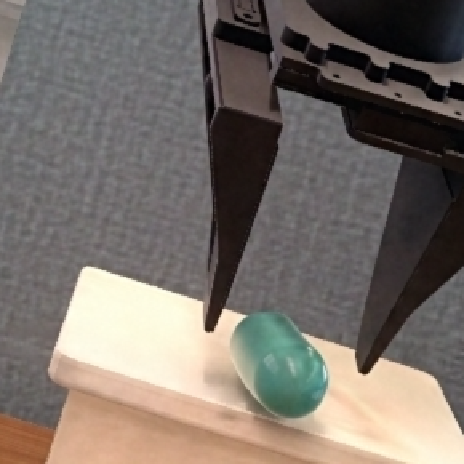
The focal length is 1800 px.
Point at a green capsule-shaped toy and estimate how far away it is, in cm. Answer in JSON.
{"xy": [287, 380], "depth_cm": 55.8}
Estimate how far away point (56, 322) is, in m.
0.85
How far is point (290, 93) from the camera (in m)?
0.83
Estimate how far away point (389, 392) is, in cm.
66.5
